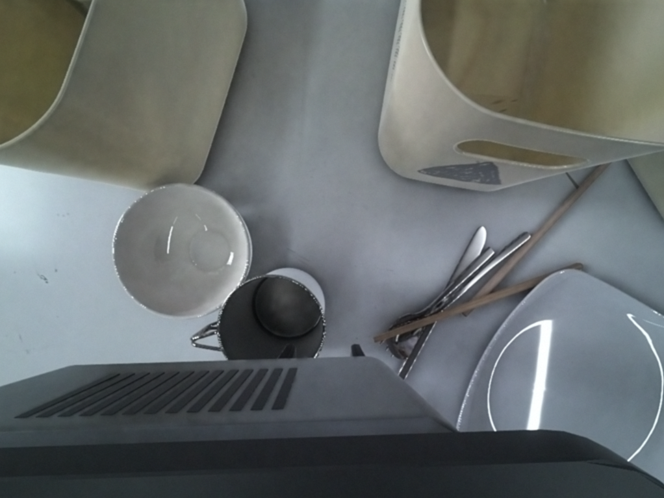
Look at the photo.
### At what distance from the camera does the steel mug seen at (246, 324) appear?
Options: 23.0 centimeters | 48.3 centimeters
23.0 centimeters

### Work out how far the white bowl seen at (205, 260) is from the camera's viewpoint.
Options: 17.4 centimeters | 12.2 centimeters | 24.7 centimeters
24.7 centimeters

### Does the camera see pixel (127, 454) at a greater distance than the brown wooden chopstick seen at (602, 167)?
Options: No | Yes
No

